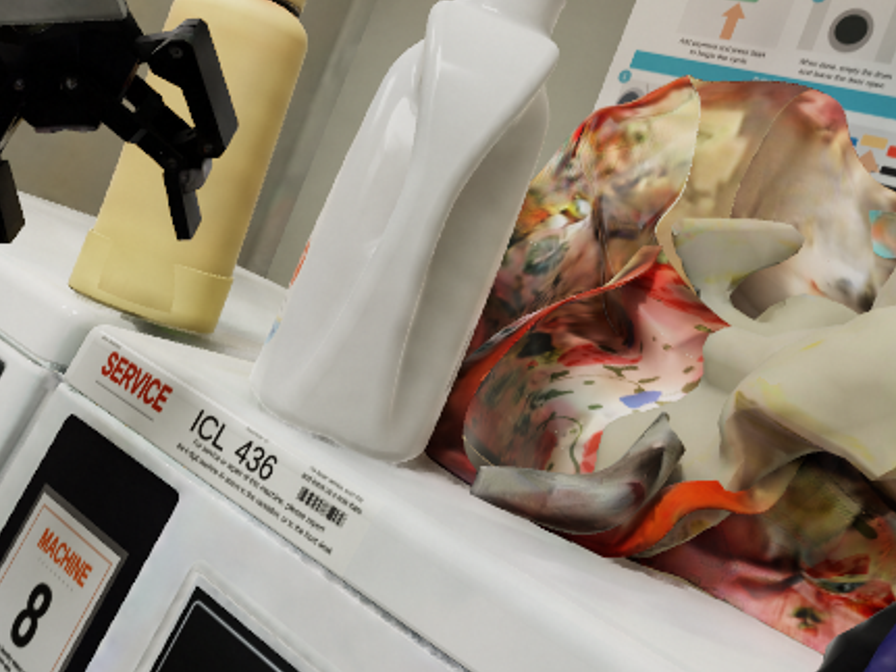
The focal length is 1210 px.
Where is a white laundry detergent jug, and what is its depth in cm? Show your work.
Pixel: (412, 311)
Edge pixels: (341, 168), (508, 240)
Size in the image = sqrt((508 - 341)^2 + (240 - 168)^2) = 182 px
True size ≈ 9.6 cm
Depth = focal length * true size / size in the image = 1210 * 9.6 / 182 = 63.8 cm
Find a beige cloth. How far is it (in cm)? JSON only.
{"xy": [863, 404], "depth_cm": 55.5}
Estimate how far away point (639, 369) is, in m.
0.717
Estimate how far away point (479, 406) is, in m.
0.801
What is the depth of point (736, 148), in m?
0.958
